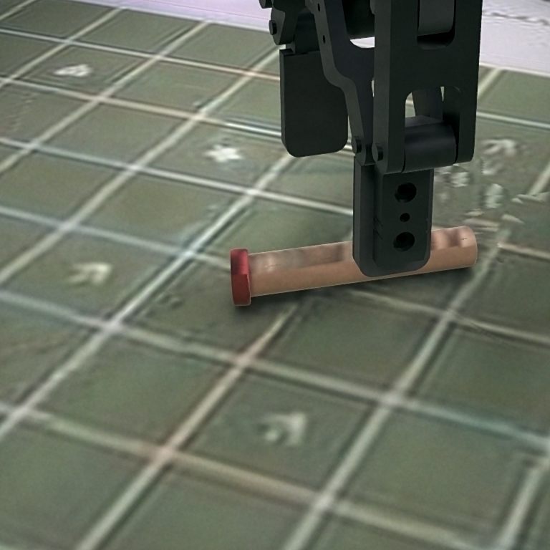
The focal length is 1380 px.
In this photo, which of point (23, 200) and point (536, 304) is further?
point (23, 200)

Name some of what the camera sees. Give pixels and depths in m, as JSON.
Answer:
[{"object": "beige stick", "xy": [254, 278], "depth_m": 0.439}]

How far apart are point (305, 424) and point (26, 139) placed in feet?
0.721

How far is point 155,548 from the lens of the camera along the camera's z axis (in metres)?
0.350

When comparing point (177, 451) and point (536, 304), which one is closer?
point (177, 451)

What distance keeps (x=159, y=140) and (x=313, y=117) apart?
106mm

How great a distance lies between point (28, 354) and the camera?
0.426 m

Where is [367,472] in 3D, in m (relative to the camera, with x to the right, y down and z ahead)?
(0.025, 0.054, 0.375)

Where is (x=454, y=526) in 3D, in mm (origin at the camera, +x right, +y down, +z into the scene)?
(46, 65, 356)

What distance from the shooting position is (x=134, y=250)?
479mm

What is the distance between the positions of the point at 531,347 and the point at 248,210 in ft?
0.416

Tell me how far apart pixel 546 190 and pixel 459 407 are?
5.53 inches

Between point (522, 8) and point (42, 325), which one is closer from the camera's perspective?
point (42, 325)

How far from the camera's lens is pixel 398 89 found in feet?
1.141

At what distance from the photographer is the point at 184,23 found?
665mm

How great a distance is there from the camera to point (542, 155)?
53.6cm

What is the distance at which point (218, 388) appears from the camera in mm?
409

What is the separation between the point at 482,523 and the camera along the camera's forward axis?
356 mm
